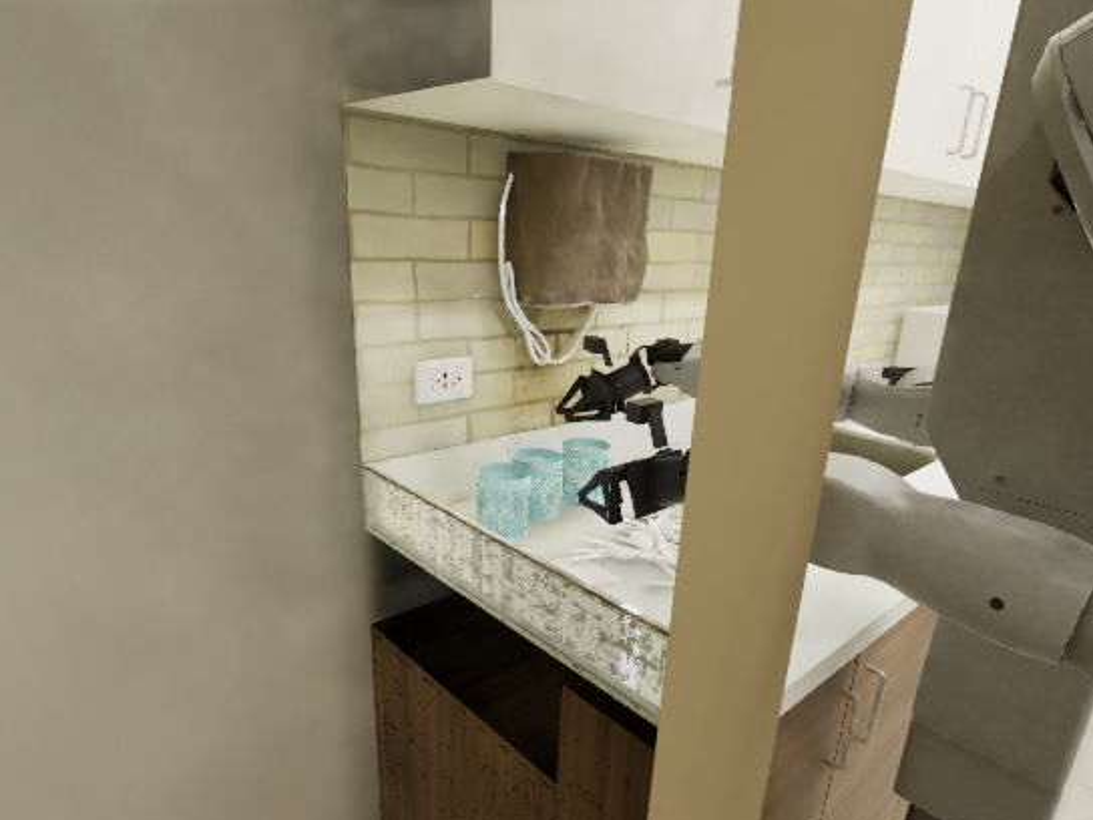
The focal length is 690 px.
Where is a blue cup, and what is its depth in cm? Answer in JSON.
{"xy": [539, 513], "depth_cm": 124.7}
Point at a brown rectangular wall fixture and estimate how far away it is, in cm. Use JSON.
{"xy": [565, 252], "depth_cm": 114.3}
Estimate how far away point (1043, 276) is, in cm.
63.6
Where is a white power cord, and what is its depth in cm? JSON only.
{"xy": [505, 280], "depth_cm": 120.2}
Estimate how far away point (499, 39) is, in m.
0.723
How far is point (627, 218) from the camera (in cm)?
120.1
